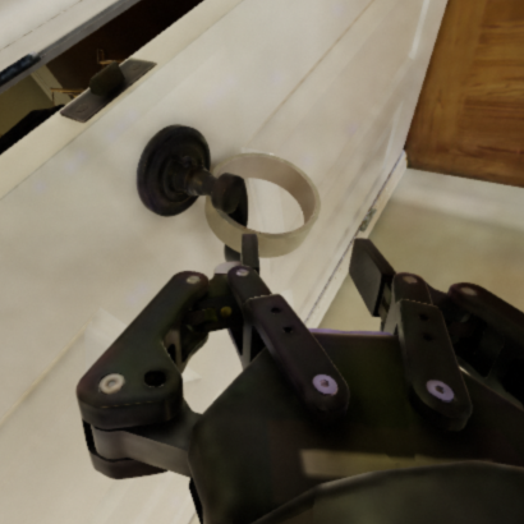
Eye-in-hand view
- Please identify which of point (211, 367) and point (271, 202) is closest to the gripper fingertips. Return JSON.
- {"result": "point (271, 202)"}
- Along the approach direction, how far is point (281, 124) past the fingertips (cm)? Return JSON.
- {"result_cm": 20.8}
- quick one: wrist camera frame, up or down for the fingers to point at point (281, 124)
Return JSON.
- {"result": "up"}
